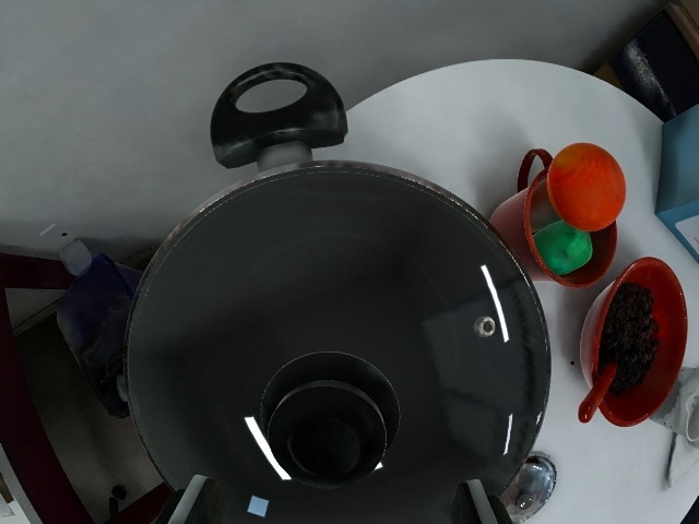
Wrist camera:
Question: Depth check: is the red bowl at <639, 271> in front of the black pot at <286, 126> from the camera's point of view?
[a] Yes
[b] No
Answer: [b] No

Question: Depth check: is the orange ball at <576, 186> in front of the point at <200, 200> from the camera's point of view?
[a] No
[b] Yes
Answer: [b] Yes

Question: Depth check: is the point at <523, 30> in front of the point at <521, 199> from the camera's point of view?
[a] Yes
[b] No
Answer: [b] No

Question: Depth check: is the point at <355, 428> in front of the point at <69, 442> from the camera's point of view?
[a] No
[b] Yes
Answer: [b] Yes

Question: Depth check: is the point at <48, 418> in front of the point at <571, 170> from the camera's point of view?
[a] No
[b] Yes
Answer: [a] No

